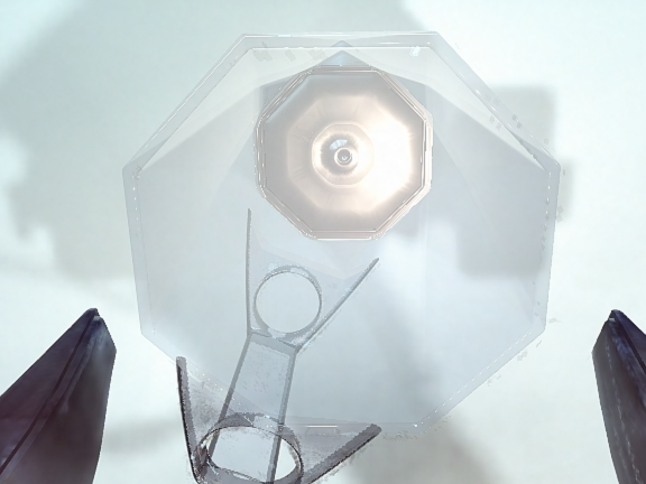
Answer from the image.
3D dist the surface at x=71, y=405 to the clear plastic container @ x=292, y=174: 12.6 cm
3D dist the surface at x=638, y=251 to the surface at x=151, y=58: 17.8 cm
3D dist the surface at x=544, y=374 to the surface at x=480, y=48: 12.2 cm
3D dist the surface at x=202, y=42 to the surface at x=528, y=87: 10.6 cm
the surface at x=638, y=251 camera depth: 22.1 cm
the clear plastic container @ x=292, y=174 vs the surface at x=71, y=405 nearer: the surface at x=71, y=405
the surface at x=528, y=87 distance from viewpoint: 20.5 cm
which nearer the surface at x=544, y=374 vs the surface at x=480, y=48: the surface at x=480, y=48
